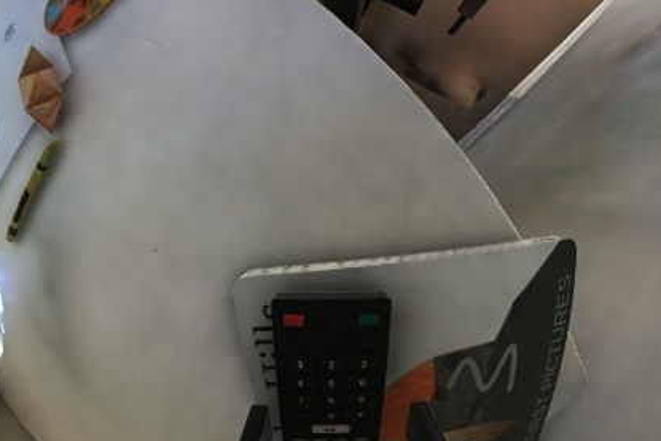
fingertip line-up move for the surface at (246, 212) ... 1.7 in to the left and 3.4 in up
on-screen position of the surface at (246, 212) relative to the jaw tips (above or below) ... above
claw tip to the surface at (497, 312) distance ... 3.5 in
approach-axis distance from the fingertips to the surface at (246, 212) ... 1.3 in
